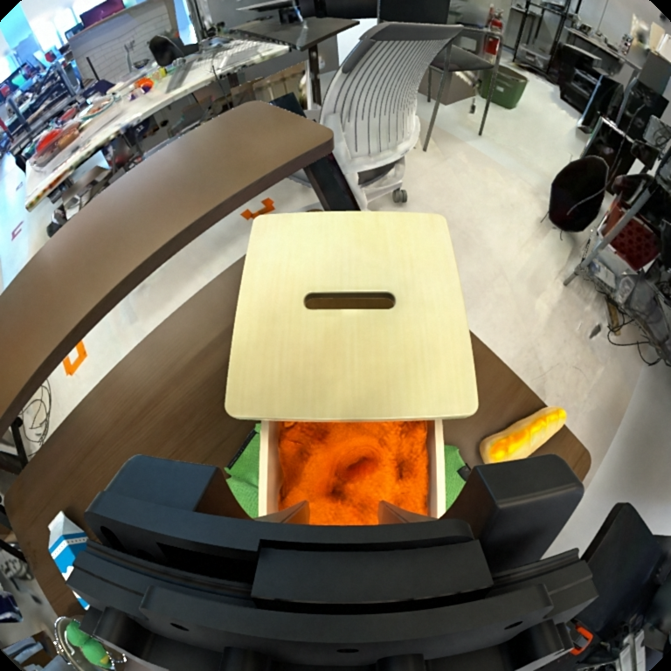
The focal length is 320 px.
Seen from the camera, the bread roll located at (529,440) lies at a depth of 9.3 inches.
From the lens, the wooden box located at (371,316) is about 7.5 inches away.
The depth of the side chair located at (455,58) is 42.2 inches.
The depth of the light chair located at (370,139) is 26.0 inches.
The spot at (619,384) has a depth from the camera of 37.7 inches.
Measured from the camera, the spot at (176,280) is 46.4 inches away.
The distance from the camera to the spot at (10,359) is 6.7 inches.
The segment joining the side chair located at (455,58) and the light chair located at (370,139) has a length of 44.1 inches.
